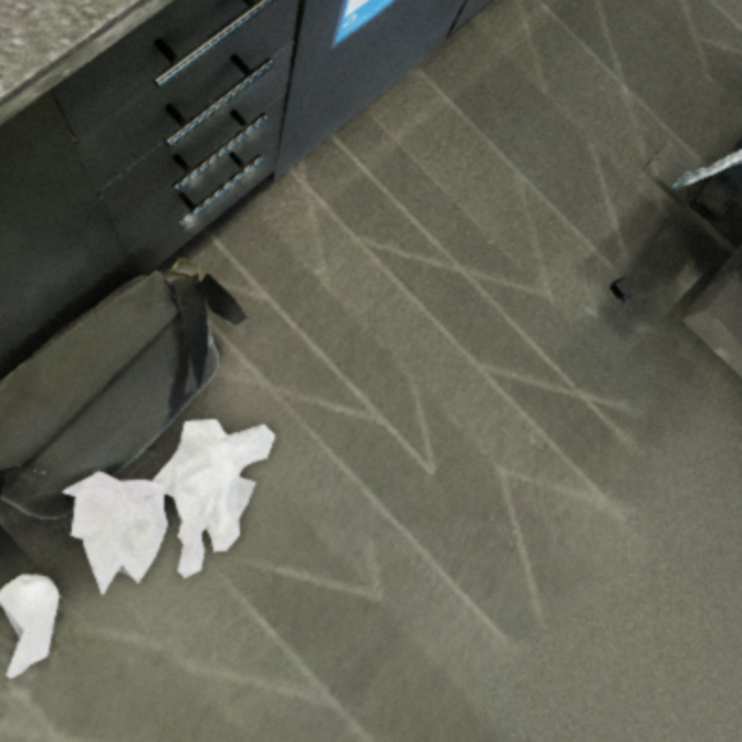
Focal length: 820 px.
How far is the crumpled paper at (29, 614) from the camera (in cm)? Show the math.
Physical size ≈ 13.5 cm
Edges: (24, 574), (35, 662)
Apparent size = √((35 − 24)² + (662 − 574)²) = 89 px
Depth = focal length × physical size ÷ apparent size = 820 × 13.5 ÷ 89 = 124.4 cm
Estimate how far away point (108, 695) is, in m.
1.311
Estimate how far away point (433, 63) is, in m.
1.649
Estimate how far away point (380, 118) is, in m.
1.605
